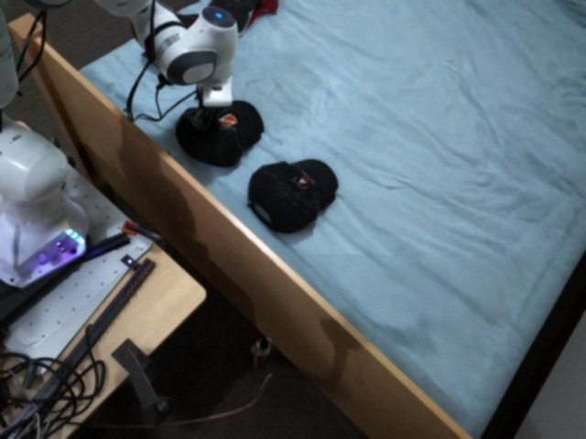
> What distance separates the black cap @ 277,189 from the camera in feet? Write numbers in words.
Four feet
> What distance separates the surface at 199,273 from the camera in feet? Write numbers in words.
Six feet
> What distance separates the surface at 115,249 from the camera in feet? Write numbers in words.
Four feet
> What distance separates the surface at 455,59 from the camera in feet? Write numbers in words.
Five feet
